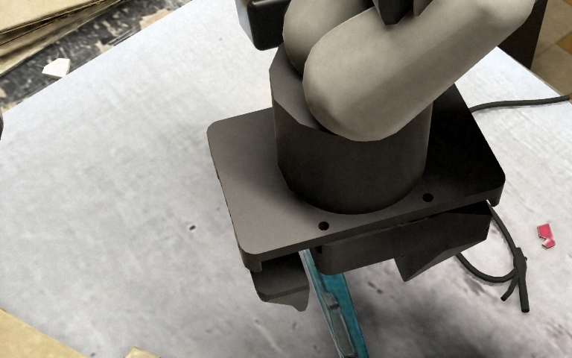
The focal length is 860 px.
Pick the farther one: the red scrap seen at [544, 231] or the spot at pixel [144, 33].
the spot at pixel [144, 33]
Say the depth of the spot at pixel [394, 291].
46.8 centimeters
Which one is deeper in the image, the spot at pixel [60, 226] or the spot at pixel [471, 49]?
the spot at pixel [60, 226]
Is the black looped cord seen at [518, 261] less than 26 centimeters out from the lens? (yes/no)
no
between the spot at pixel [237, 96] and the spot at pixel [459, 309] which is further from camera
the spot at pixel [237, 96]
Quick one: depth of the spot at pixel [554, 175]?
50.7 centimeters
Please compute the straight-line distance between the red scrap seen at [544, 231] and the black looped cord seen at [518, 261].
2.8 centimeters
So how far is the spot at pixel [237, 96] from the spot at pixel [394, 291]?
16.2 centimeters
